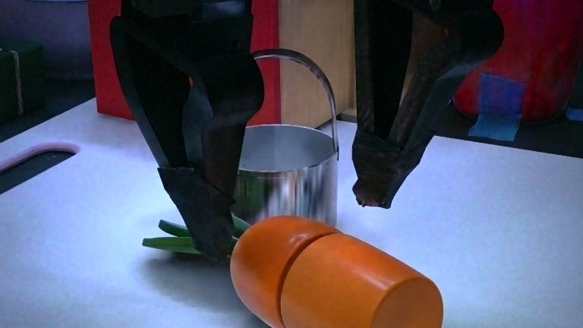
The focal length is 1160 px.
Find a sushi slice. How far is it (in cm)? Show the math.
Position in the image: (29, 71)
Edges: (21, 39), (25, 114)
Apparent size = sqrt((25 - 21)**2 + (114 - 39)**2) = 75 px
Physical size ~ 4.2 cm
Depth = focal length * physical size / apparent size = 1160 * 4.2 / 75 = 65.0 cm
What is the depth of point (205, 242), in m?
0.366
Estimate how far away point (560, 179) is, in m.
0.542
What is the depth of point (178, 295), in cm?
42.9
